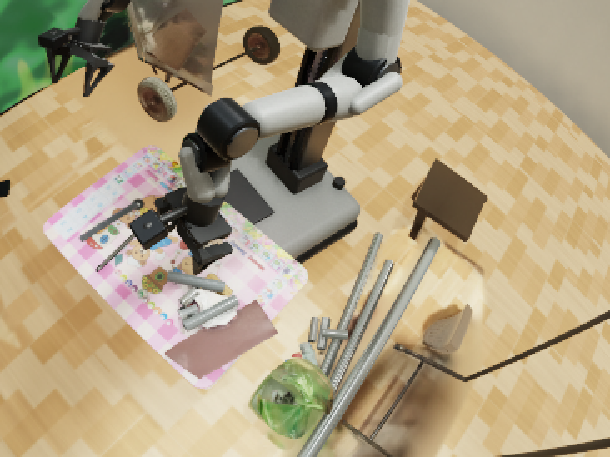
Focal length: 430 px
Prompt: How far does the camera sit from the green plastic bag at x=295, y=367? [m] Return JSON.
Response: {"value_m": 1.15}

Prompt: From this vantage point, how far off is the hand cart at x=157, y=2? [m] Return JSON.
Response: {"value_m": 1.51}

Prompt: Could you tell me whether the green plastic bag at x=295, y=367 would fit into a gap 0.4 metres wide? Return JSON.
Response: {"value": true}

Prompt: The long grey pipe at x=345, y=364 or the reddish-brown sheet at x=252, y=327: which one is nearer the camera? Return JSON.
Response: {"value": "reddish-brown sheet"}

